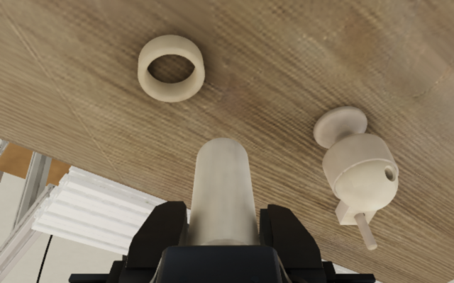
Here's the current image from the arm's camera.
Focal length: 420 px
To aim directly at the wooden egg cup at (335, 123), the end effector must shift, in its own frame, down.
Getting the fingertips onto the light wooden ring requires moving 4.1cm to the left, 2.4cm up and 11.8cm forward.
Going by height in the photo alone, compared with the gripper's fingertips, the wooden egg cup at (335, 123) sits higher.
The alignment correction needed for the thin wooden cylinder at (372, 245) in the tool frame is 12.9cm to the right and 12.8cm down.
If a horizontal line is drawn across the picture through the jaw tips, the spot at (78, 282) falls below it.
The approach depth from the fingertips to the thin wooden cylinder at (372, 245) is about 15.3cm.
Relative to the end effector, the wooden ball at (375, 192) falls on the right.
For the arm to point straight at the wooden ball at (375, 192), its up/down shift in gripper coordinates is 3.7cm down.
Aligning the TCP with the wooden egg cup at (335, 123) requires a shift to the right.
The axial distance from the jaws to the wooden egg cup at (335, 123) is 14.9cm.
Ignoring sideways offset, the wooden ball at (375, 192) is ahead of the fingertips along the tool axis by 8.8cm.
